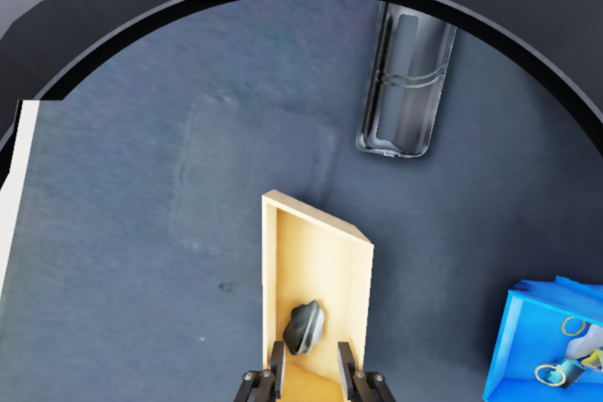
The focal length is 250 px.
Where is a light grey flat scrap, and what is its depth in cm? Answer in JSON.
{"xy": [578, 350], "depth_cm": 22.0}
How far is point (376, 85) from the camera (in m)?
0.182
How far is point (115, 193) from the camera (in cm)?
20.5
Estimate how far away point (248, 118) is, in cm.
19.2
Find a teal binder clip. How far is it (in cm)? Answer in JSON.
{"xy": [564, 365], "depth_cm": 22.1}
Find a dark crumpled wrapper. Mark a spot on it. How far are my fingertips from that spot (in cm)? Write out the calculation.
Where the fingertips would meet: pixel (311, 353), depth ≈ 16.9 cm
Dark crumpled wrapper: pixel (309, 320), depth ≈ 18.8 cm
Ahead = object depth - fingertip depth = 18.8 - 16.9 = 1.9 cm
Right of the fingertips ≈ -0.1 cm
Down from the fingertips ≈ -1.5 cm
Straight-line distance = sqrt(ahead^2 + right^2 + down^2) = sqrt(1.9^2 + (-0.1)^2 + (-1.5)^2) = 2.4 cm
